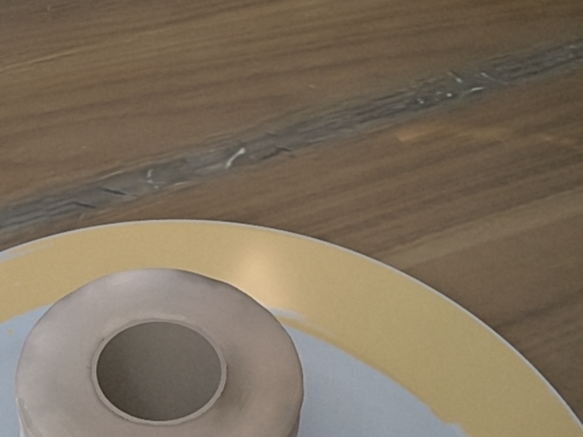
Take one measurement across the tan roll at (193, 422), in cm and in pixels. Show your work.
Real span ≈ 6.6 cm
Edge pixels: (19, 422), (299, 422)
Span in pixels = 299 − 19 = 280 px
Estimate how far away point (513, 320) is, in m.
0.405
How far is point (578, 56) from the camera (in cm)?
51.7
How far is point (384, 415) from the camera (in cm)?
37.3
